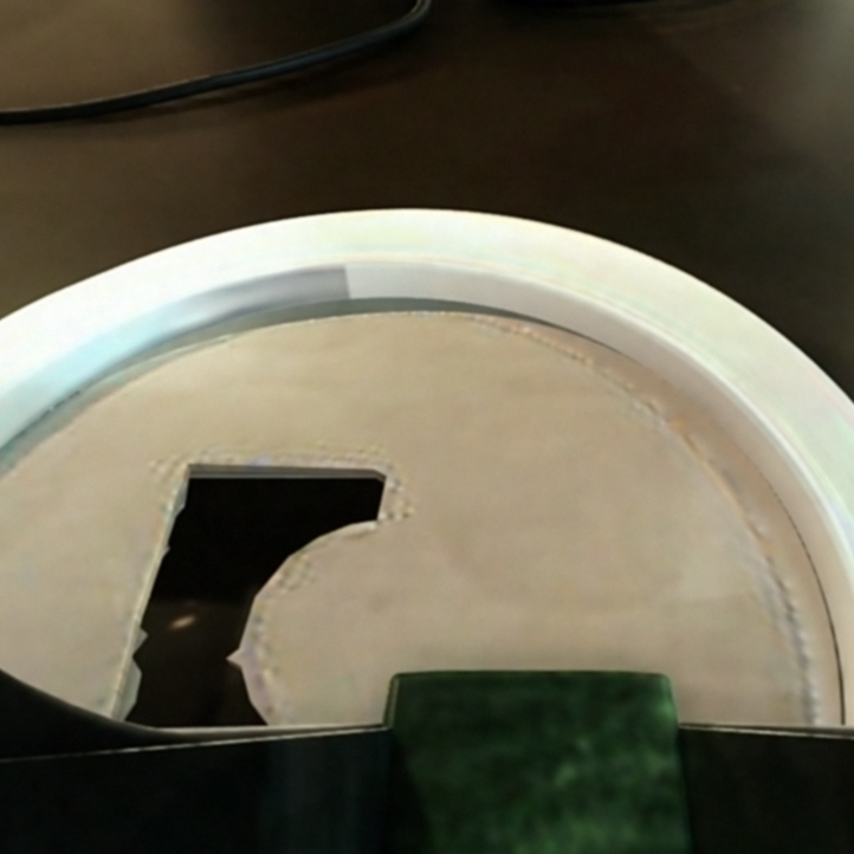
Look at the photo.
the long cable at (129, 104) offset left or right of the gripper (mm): left: 102
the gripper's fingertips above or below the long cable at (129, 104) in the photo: below
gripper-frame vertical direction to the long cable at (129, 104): up
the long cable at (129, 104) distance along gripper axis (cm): 18
